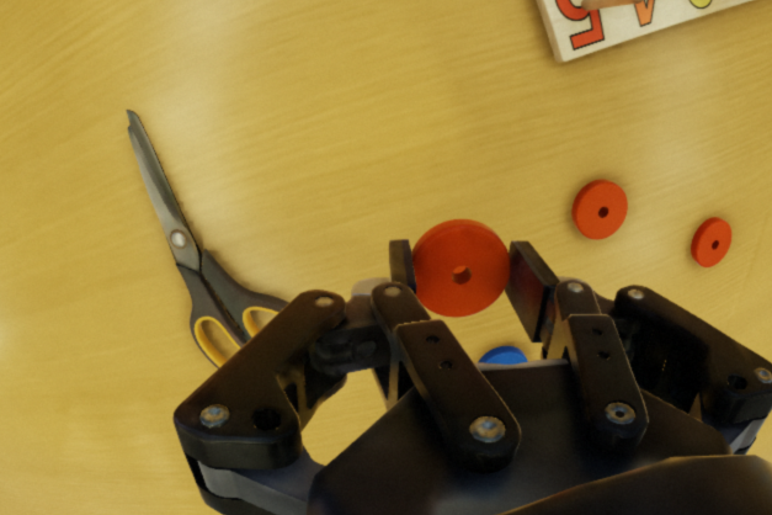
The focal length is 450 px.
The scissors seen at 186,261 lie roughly 17.4 cm from the fingertips.
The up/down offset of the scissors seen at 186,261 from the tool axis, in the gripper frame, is 4.2 cm down.
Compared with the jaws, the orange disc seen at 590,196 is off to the right.
